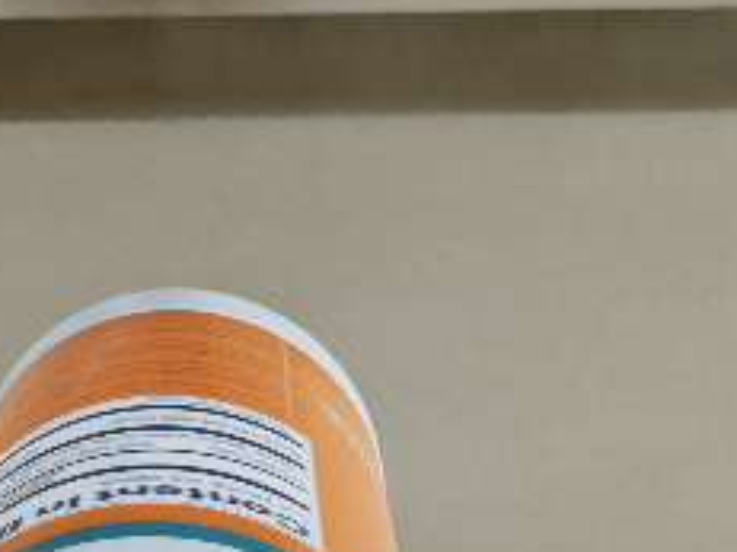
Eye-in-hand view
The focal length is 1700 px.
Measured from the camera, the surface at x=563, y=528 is 32.5 centimeters away.
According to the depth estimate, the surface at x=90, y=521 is 14.3 centimeters from the camera.
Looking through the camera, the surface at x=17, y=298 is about 30.2 centimeters away.
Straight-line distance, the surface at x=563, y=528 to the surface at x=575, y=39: 9.2 centimeters.
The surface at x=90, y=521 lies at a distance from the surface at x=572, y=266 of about 17.9 centimeters.
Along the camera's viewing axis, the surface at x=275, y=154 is 29.9 centimeters out.
